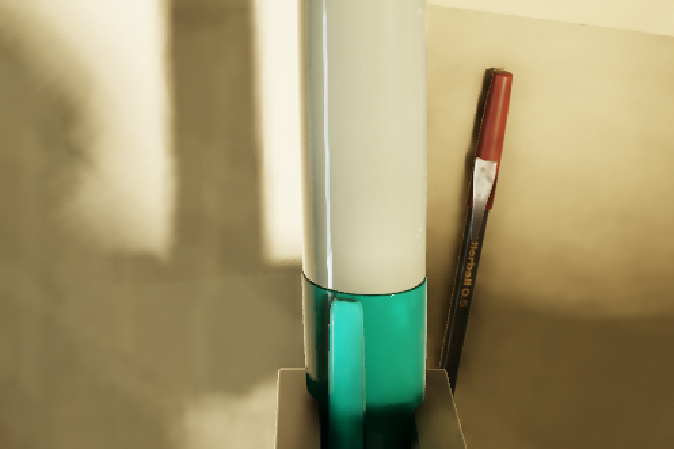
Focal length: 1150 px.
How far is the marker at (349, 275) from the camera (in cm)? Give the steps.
Actual size ≈ 1.9 cm
Endpoints: (302, 275), (425, 275)
Size in the image = 425 - 302 = 123 px
Distance from the camera = focal length · actual size / size in the image = 1150 · 1.9 / 123 = 17.8 cm
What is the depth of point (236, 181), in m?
0.23
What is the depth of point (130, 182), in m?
0.23
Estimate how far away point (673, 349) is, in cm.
51.4
